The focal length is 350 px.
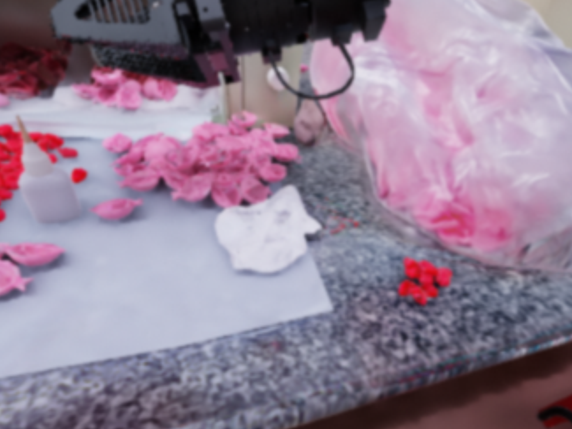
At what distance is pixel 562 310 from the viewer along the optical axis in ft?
0.952

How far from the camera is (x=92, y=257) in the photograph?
0.983ft

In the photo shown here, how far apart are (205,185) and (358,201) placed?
0.168 m

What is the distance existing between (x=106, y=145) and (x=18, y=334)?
238mm

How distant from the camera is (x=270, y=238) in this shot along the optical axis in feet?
1.058

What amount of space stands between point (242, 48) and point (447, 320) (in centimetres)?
25.8

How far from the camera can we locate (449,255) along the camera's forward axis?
0.337 metres

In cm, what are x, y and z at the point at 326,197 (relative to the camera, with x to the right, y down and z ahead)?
(4.9, -1.6, 40.0)

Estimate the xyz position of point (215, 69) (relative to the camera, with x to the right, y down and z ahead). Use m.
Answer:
(-0.048, -0.102, 0.267)

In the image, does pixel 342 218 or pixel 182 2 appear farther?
pixel 342 218

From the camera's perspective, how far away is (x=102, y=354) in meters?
0.232

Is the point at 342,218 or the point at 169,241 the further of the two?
the point at 342,218

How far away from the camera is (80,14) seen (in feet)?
0.766

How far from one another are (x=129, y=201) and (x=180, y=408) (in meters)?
0.202

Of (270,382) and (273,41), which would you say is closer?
(270,382)

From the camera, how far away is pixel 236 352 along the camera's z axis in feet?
0.788

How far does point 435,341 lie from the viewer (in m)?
0.256

